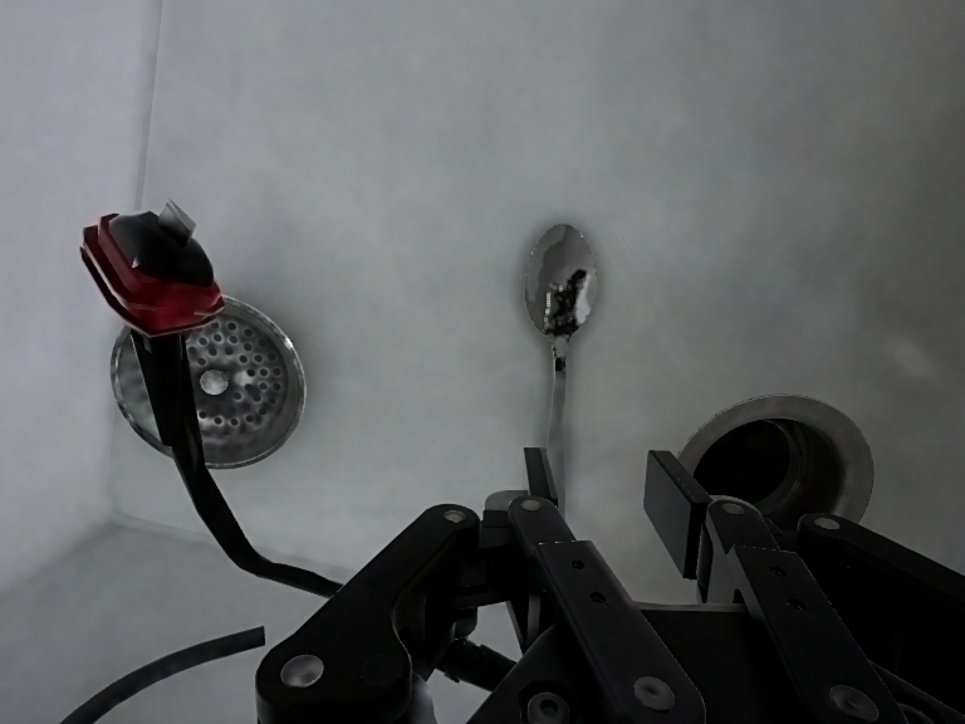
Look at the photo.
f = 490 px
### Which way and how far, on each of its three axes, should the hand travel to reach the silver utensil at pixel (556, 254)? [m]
Left by 0.002m, up by 0.073m, forward by 0.091m.

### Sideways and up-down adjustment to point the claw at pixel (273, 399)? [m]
Left by 0.136m, up by 0.007m.

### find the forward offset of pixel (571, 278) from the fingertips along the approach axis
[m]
0.093m.

